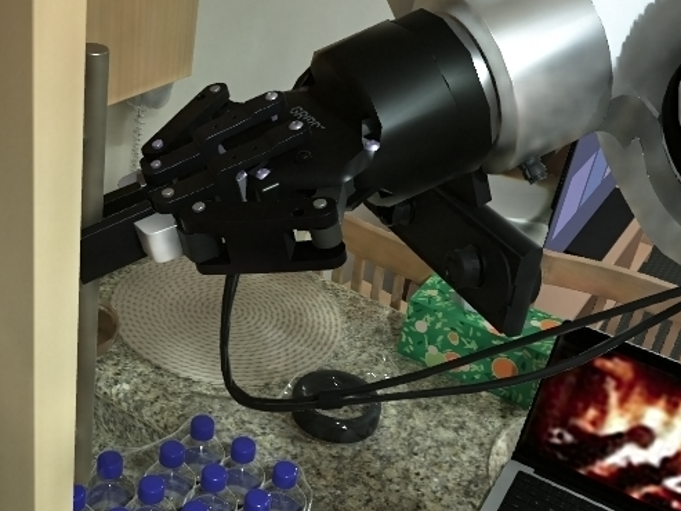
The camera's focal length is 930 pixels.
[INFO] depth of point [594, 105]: 39.7 cm
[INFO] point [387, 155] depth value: 37.0 cm
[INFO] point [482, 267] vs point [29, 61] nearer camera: point [29, 61]
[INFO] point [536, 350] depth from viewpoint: 136.3 cm
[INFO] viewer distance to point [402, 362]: 145.9 cm
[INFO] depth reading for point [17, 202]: 30.1 cm
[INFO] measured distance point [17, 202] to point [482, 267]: 21.2 cm
